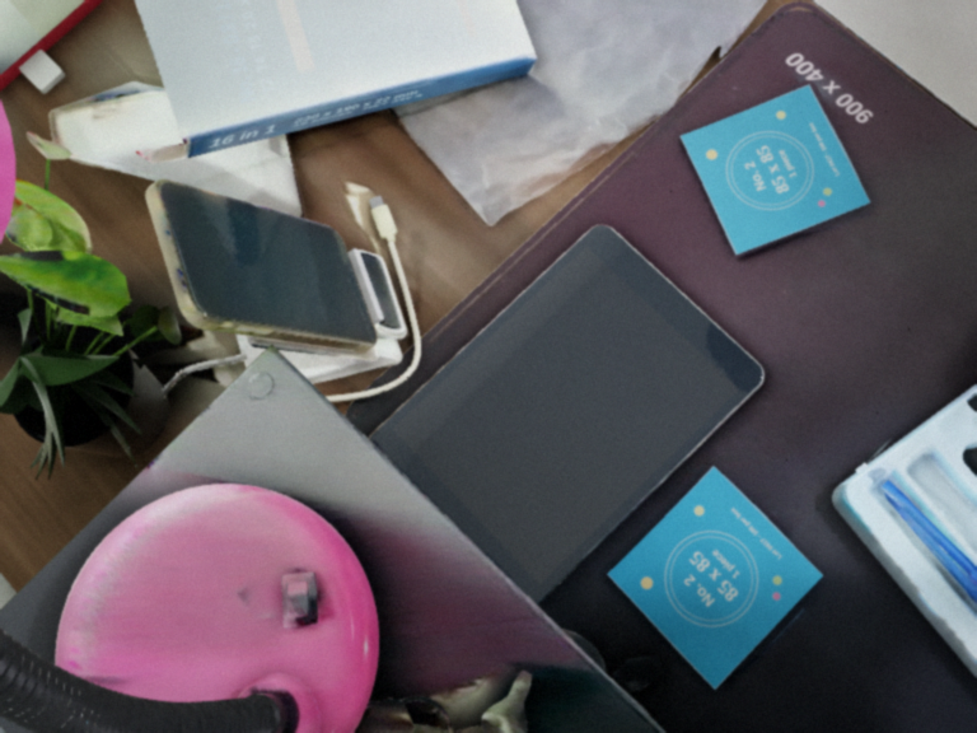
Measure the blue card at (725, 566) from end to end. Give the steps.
Real size: about 8.8 cm
Opposite edges: (661, 632), (770, 520)
Apparent size = sqrt((770 - 661)^2 + (632 - 520)^2) = 156 px
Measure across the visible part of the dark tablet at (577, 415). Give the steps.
Real size: about 13.9 cm
Opposite edges: (488, 324), (653, 492)
Apparent size = sqrt((653 - 488)^2 + (492 - 324)^2) = 235 px
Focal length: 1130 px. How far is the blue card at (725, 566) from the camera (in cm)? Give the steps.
Distance from the camera = focal length * real size / apparent size = 1130 * 8.8 / 156 = 63.7 cm
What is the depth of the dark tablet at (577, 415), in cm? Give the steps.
Distance from the camera = focal length * real size / apparent size = 1130 * 13.9 / 235 = 66.8 cm
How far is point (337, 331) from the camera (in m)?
0.64
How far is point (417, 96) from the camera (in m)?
0.69
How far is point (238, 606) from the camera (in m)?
0.46
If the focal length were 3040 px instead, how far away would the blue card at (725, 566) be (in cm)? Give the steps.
Distance from the camera = focal length * real size / apparent size = 3040 * 8.8 / 156 = 171.5 cm
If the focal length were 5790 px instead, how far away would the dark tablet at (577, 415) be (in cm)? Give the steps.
Distance from the camera = focal length * real size / apparent size = 5790 * 13.9 / 235 = 342.5 cm
